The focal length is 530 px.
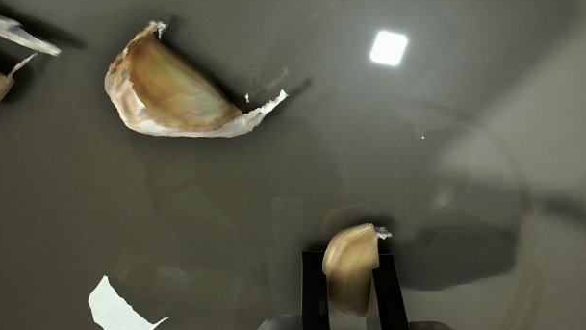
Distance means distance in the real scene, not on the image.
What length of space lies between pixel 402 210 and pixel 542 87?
5.1cm

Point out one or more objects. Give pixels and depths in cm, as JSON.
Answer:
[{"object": "garlic clove", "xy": [360, 244], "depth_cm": 15.0}, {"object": "white garlic peel", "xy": [113, 309], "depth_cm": 16.9}]

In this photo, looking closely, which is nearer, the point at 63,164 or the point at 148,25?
the point at 148,25

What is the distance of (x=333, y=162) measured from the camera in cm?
15.0

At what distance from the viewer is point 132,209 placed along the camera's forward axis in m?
0.158

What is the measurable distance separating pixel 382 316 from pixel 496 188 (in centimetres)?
5.2

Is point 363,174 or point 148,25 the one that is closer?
point 148,25

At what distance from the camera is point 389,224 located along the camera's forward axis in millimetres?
158

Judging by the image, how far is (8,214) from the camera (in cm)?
15.9

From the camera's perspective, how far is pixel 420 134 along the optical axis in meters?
0.146

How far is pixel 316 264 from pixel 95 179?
6.8 centimetres

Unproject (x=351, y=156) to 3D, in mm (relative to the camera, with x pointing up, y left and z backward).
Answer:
(2, -17, -149)

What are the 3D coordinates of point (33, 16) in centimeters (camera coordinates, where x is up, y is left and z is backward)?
(3.7, 6.5, -13.4)

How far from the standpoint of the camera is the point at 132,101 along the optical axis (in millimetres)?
121

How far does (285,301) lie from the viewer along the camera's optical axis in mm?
171

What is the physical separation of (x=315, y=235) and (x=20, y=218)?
3.49 inches

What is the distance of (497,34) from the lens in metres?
0.133
